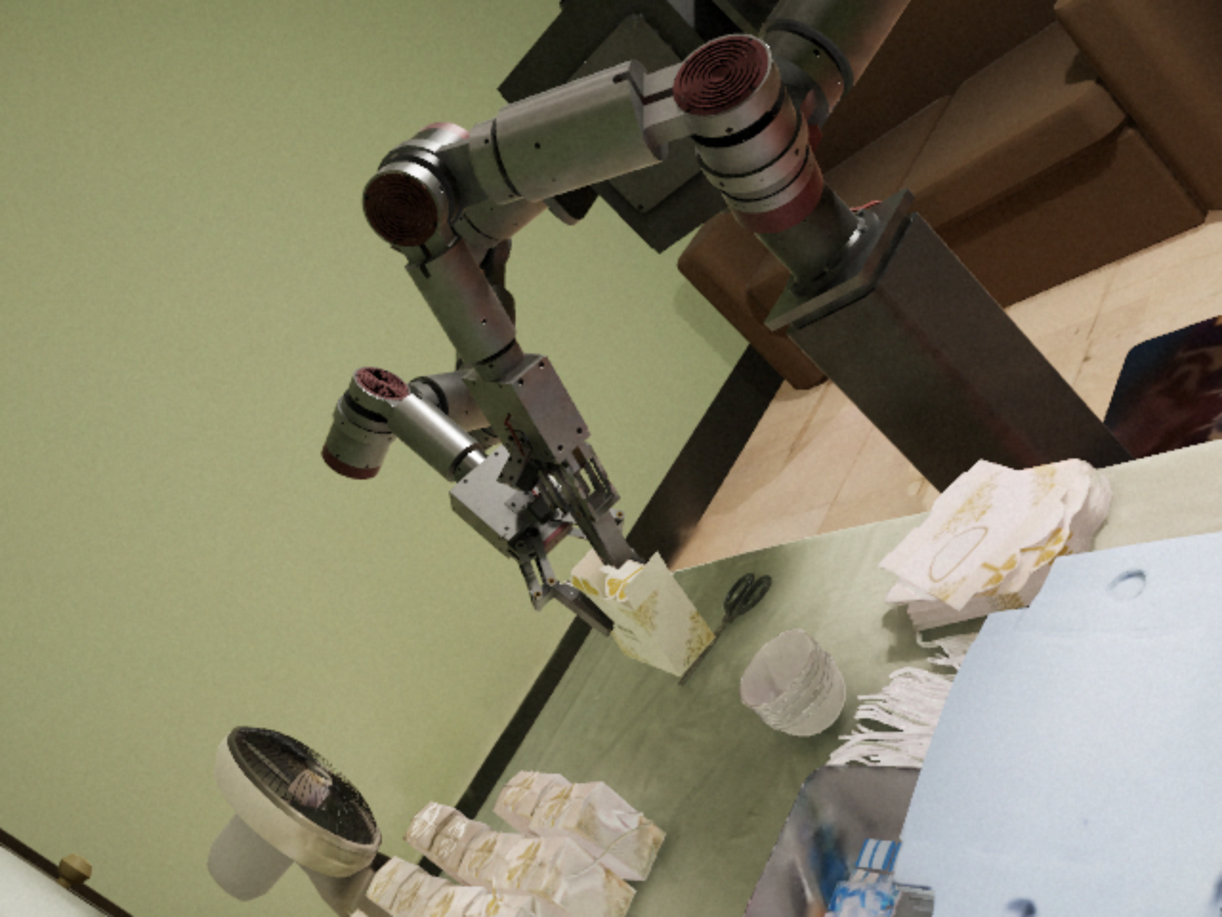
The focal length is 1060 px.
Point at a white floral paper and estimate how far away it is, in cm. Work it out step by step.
Pixel: (978, 505)
Edges: (920, 589), (1032, 476)
Size in pixels = √((1032 − 920)² + (589 − 476)²) = 159 px
True size ≈ 13.4 cm
Depth = focal length × true size / size in pixels = 1060 × 13.4 / 159 = 89.3 cm
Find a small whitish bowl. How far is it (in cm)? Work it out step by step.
Pixel: (778, 675)
Edges: (744, 703), (809, 638)
Size in pixels = √((809 − 744)² + (703 − 638)²) = 92 px
True size ≈ 8.0 cm
Depth = focal length × true size / size in pixels = 1060 × 8.0 / 92 = 92.2 cm
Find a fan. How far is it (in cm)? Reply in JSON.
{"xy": [310, 831], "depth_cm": 138.6}
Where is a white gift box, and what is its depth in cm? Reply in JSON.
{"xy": [648, 614], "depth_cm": 93.9}
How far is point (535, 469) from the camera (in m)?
0.884
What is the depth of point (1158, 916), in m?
0.490
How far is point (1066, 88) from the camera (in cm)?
231.0
